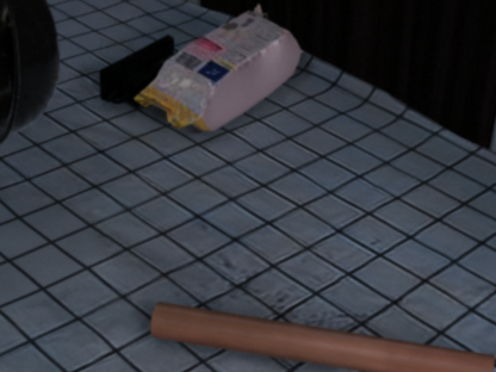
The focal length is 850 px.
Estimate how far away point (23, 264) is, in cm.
66.9
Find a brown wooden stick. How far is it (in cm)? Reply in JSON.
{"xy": [255, 333], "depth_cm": 59.0}
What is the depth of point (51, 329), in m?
0.614
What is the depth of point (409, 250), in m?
0.717
